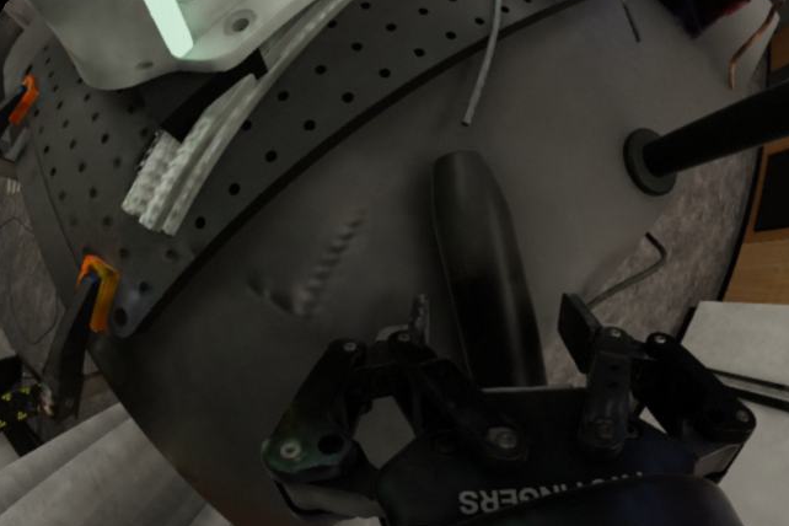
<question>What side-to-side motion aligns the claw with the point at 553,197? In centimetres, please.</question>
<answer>4.3 cm right</answer>
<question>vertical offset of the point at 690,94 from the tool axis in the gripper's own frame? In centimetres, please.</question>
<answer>15.2 cm up</answer>
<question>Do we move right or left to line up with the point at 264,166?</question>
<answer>left</answer>
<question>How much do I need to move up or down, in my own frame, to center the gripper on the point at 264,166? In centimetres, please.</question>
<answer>7.1 cm up</answer>
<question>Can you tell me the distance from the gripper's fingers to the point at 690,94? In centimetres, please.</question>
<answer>28.6 cm</answer>
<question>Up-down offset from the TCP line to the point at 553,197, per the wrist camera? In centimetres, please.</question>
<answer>4.9 cm up</answer>
